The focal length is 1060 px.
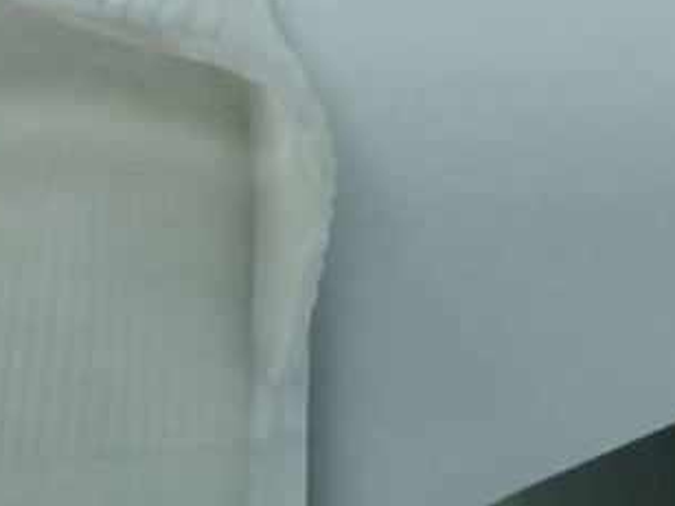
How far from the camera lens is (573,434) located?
0.168 metres

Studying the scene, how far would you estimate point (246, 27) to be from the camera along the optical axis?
0.147 m

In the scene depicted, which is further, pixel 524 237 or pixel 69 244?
pixel 524 237

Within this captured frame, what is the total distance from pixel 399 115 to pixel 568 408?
2.87 inches

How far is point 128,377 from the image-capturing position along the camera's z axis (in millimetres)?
153

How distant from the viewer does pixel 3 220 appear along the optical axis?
16.9 centimetres

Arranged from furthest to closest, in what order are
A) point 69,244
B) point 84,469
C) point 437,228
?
point 437,228 → point 69,244 → point 84,469

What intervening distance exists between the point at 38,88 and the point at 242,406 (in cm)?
7.9

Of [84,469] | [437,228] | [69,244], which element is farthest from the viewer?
[437,228]

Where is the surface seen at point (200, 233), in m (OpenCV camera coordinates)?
(-0.022, -0.003, 0.173)

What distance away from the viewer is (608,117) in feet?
0.735

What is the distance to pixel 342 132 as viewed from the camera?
210 mm

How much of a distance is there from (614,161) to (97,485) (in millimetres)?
125

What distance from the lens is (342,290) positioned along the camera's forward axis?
0.596ft

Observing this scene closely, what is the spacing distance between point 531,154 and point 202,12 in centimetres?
8.9

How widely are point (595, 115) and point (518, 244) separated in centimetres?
4.4

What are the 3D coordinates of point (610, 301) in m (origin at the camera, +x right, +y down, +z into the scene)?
(0.047, 0.008, 0.189)

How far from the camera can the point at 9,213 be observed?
170 millimetres

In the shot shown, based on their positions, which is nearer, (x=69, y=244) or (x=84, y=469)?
(x=84, y=469)

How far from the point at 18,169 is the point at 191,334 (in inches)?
1.77

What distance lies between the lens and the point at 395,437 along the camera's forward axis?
0.163 metres

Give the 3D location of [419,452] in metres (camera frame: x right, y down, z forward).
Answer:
(0.012, 0.030, 0.162)
